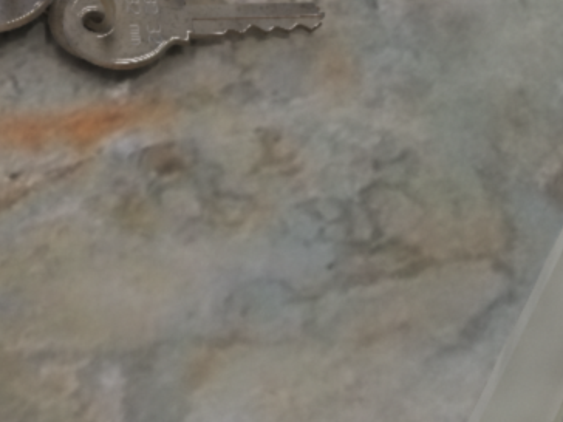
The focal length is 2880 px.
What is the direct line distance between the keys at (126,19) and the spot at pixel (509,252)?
Roughly 6.8 cm
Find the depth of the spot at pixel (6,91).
Roughly 43.0 cm
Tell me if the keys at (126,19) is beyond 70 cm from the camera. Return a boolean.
False
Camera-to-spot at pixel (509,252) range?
Roughly 41.6 cm
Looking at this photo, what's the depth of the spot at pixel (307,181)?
Roughly 42.2 cm
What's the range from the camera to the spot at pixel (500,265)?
Roughly 41.5 cm
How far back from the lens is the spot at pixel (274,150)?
Roughly 42.6 cm
